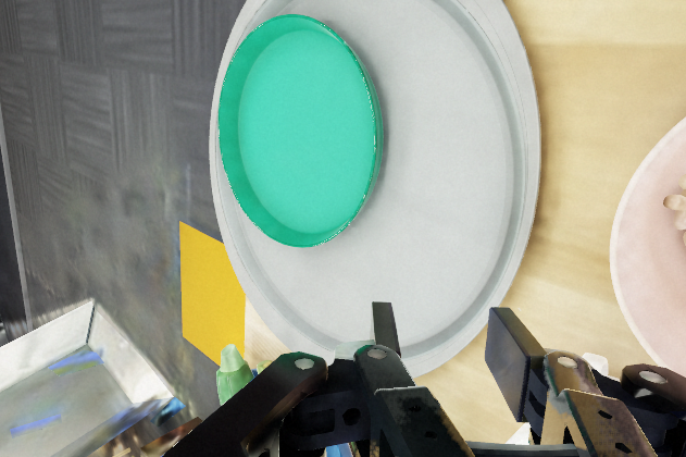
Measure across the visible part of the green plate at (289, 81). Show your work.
Real span ≈ 18.4 cm
Edges: (292, 14), (308, 246)
Span in the image = √((308 - 292)² + (246 - 14)²) = 233 px
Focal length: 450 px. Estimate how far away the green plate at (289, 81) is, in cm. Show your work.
Distance = focal length · real span / span in the image = 450 · 18.4 / 233 = 35.5 cm
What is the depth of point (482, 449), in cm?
8.8
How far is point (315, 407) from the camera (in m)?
0.109
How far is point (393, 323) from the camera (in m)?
0.143
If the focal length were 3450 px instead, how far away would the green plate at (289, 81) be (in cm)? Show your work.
Distance = focal length · real span / span in the image = 3450 · 18.4 / 233 = 272.4 cm
